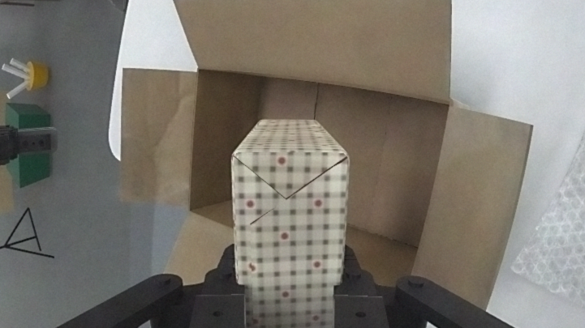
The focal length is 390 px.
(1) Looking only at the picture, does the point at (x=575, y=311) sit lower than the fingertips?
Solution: Yes.
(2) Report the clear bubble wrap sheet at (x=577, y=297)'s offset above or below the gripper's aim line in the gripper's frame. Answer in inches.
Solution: You'd move 3.2 inches down.
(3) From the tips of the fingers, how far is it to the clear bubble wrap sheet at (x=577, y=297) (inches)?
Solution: I'd put it at 11.0 inches.
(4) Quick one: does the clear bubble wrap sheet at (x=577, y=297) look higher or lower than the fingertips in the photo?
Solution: The clear bubble wrap sheet at (x=577, y=297) is lower in the photo.
